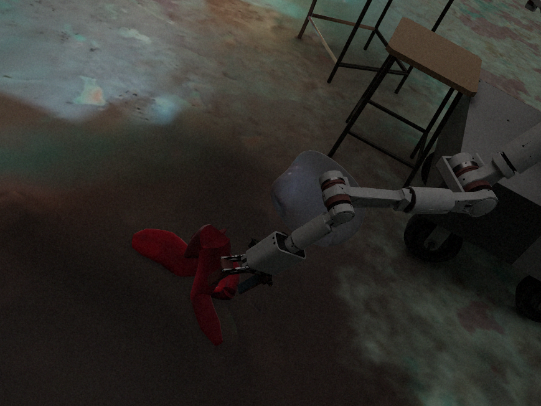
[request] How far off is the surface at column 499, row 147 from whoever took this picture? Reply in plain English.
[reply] From the viewpoint of this photo, the surface at column 499, row 147 is 1.55 meters away.
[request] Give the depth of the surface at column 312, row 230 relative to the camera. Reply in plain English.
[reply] The surface at column 312, row 230 is at a depth of 1.07 meters.
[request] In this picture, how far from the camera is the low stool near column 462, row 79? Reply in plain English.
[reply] The distance from the camera to the low stool near column 462, row 79 is 1.69 meters.
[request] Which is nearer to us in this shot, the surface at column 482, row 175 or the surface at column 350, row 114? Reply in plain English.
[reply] Looking at the surface at column 482, row 175 and the surface at column 350, row 114, what sits nearer the lens is the surface at column 482, row 175.
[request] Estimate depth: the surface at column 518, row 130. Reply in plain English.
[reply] The surface at column 518, row 130 sits 1.68 meters from the camera.
